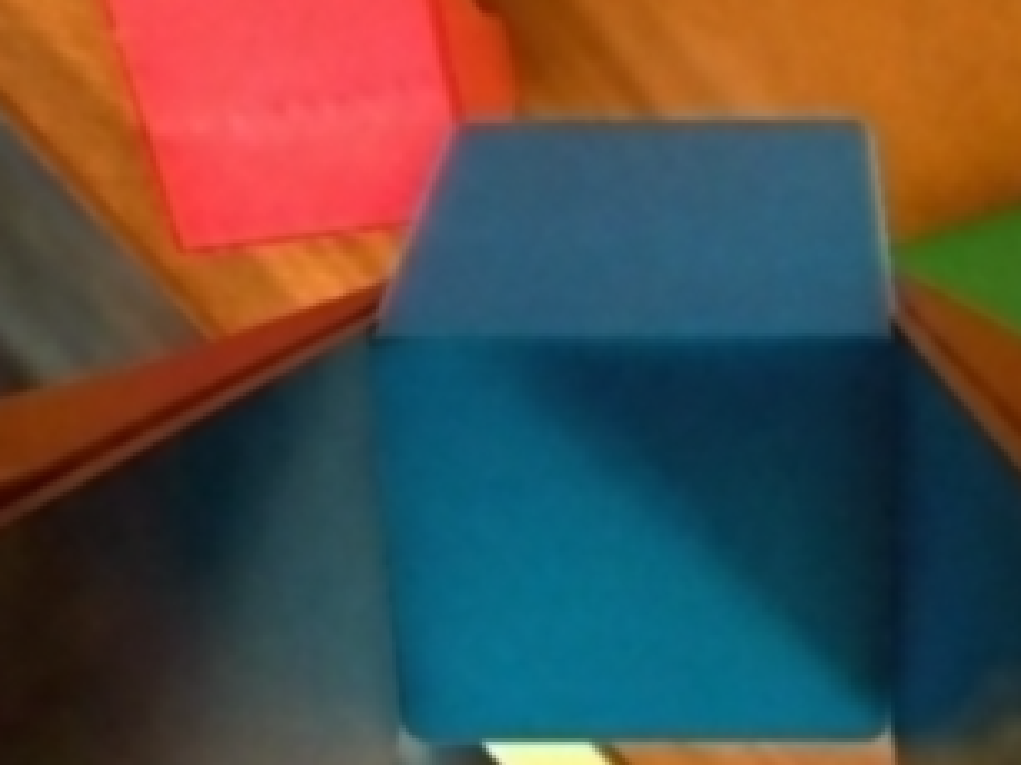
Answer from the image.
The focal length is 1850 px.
**Question:** From this photo, how wide is the blue cube seen at x=653, y=330? (in cm) No need to be exact.
**Answer:** 3

**Question:** distance from camera to the blue cube seen at x=653, y=330? (in cm) No need to be exact.
**Answer:** 10

